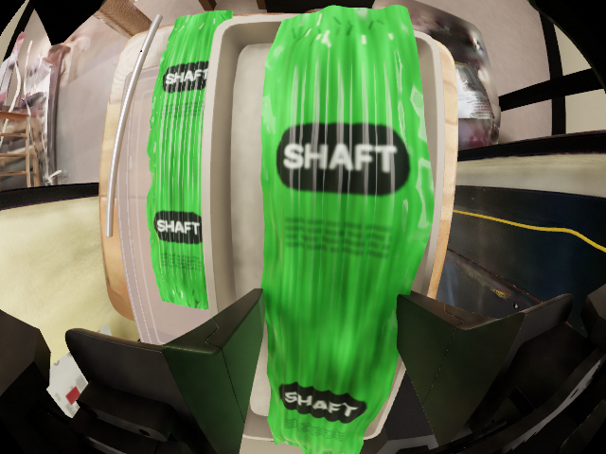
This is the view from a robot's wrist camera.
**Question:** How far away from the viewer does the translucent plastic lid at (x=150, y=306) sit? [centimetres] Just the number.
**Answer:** 19.1

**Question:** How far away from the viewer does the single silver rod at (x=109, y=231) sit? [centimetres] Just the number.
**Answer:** 17.0

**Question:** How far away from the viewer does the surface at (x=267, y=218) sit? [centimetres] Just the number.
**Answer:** 10.0

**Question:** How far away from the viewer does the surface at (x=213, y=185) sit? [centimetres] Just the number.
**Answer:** 10.6

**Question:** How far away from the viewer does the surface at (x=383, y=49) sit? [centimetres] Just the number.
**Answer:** 6.7

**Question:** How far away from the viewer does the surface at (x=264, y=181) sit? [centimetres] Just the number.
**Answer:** 9.6

